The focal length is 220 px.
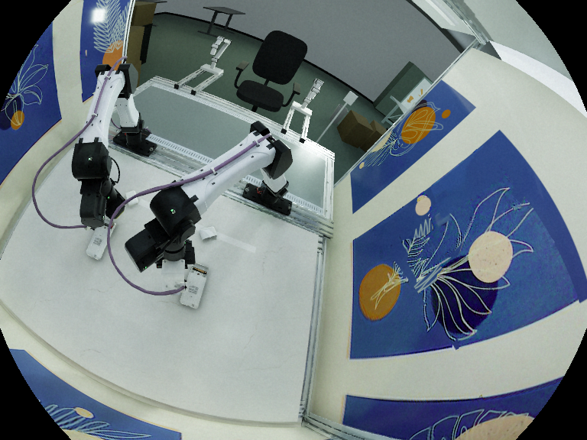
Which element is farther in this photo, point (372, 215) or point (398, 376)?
point (372, 215)

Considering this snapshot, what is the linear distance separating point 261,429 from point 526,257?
73.9cm

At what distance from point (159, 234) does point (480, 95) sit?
2.811ft

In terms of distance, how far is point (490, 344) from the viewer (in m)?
0.216

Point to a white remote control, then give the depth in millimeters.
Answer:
(198, 284), 549 millimeters

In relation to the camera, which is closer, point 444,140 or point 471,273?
point 471,273

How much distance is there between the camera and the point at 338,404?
45.2 cm

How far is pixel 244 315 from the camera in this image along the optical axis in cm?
58.5

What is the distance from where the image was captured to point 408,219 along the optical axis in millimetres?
548

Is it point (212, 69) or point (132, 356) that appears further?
point (212, 69)

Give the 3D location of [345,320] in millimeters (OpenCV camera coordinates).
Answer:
(164, 319, 619)

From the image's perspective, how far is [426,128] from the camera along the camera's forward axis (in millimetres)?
576

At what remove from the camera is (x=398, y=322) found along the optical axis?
0.438m

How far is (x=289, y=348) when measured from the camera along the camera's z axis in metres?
0.589

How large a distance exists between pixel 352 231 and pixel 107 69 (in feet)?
3.072

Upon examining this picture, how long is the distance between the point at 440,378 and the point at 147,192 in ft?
2.079

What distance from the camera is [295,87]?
71.58 inches

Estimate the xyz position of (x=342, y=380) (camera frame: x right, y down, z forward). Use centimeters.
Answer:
(14.3, 46.5, 49.4)
